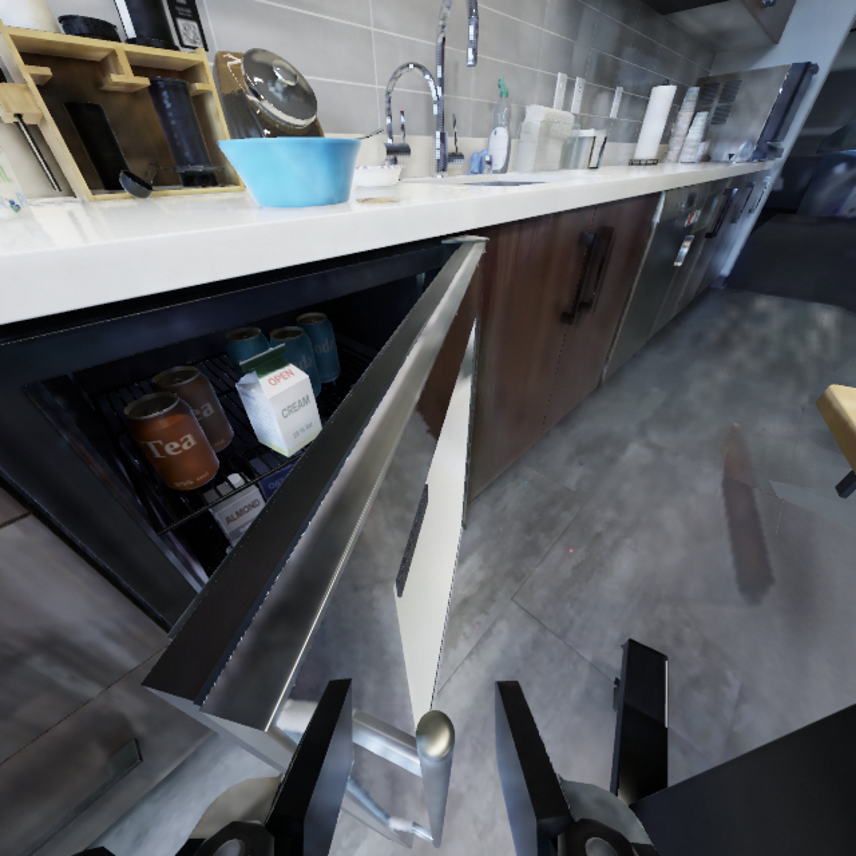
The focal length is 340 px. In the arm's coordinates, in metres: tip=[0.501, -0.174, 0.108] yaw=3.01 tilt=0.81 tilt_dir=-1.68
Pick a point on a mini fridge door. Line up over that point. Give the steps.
Mini fridge door: pixel (317, 546)
Spot straight below the gripper: (422, 728)
Offset right in the picture ≈ -0.035 m
Offset up in the picture ≈ 0.041 m
Picture right, in the arm's axes = (cos(yaw), sin(yaw)) = (cos(3.01), sin(3.01)) = (-0.991, 0.131)
Picture up, in the arm's axes = (-sin(yaw), cos(yaw)) = (-0.131, -0.991)
Move = offset right * picture right + offset up * picture up = -0.035 * (-0.991, 0.131) + 0.041 * (-0.131, -0.991) = (0.029, -0.045) m
Target = tip + move = (0.501, -0.174) + (0.029, -0.045) = (0.530, -0.219) m
Distance to move = sqrt(0.029^2 + (-0.045)^2) = 0.054 m
Lined up before the move (within 0.02 m)? 0.054 >= 0.02, so no
